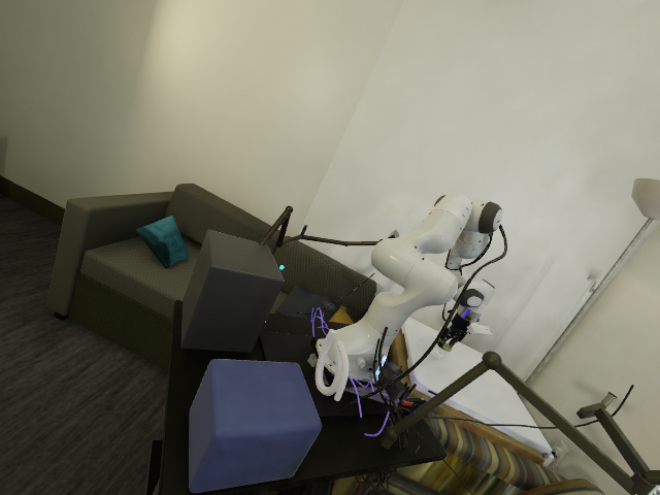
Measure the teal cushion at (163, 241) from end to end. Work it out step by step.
Real size ≈ 23.5 cm
Opposite edges: (154, 222), (173, 263)
Size in pixels = √((173 - 154)² + (263 - 222)²) = 45 px
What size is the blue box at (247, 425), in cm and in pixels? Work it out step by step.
Real size ≈ 25.0 cm
Opposite edges: (189, 425), (321, 425)
Size in pixels = 321 - 189 = 132 px
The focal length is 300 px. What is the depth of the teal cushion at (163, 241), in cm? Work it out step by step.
Depth = focal length · real size / size in pixels = 300 · 23.5 / 45 = 156.7 cm
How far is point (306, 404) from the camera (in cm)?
58.6
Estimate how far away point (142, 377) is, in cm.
146.2
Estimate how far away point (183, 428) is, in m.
0.59
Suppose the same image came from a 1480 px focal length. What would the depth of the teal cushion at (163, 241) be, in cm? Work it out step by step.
Depth = focal length · real size / size in pixels = 1480 · 23.5 / 45 = 772.9 cm
